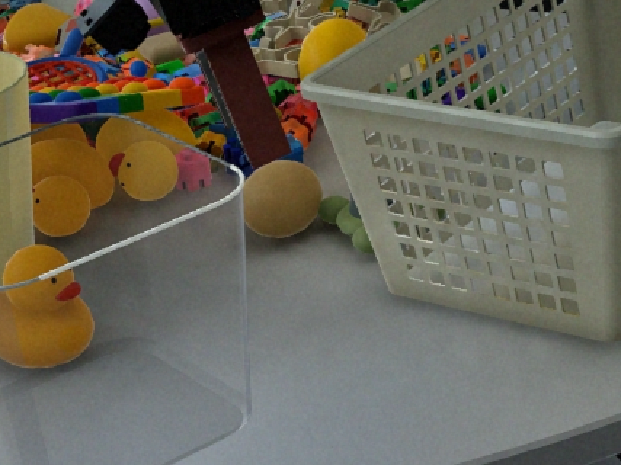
Query: Distance of the cream mesh basket at (601, 244) from the lens?
Result: ~823 mm
Query: I'd like the distance from the camera to the spot at (57, 34).
Result: ~1205 mm
Query: Estimate the camera's range to the spot at (375, 42).
Result: ~904 mm
Query: Is the spot at (214, 15) or is the spot at (83, 3) the farther one from the camera?
Result: the spot at (83, 3)
Query: i need the depth for the spot at (422, 195)
Result: ~867 mm
Query: Along the viewing direction, how far away is the spot at (573, 313)?
Result: ~876 mm
Query: What distance separates the spot at (346, 151) from the camera?
Result: ~878 mm
